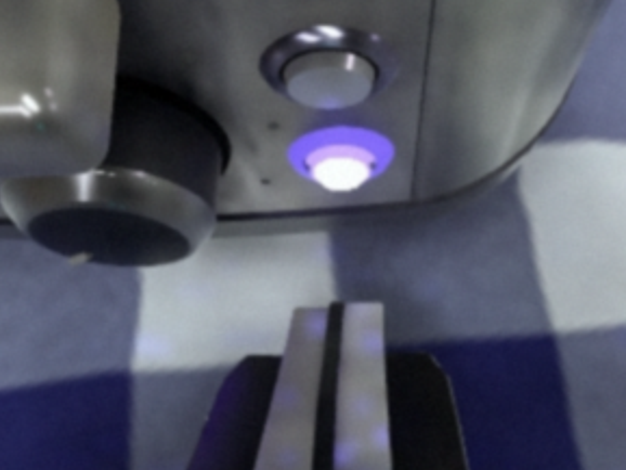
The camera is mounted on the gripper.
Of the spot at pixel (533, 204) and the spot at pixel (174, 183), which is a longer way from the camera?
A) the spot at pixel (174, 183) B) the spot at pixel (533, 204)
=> B) the spot at pixel (533, 204)
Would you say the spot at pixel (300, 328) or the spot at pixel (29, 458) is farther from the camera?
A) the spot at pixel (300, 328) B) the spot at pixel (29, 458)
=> B) the spot at pixel (29, 458)
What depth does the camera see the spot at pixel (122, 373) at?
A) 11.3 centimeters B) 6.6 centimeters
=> A) 11.3 centimeters
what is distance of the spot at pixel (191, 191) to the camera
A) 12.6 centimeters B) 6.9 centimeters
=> B) 6.9 centimeters
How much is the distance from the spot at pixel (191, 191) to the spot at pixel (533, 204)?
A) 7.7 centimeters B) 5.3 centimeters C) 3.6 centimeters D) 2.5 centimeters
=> A) 7.7 centimeters
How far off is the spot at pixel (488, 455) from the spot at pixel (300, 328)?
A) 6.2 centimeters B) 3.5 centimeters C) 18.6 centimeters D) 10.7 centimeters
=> A) 6.2 centimeters
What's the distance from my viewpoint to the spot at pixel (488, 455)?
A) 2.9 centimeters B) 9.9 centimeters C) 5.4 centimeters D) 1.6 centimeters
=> B) 9.9 centimeters
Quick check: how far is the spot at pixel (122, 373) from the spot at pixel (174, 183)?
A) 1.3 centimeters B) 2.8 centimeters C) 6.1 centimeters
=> C) 6.1 centimeters
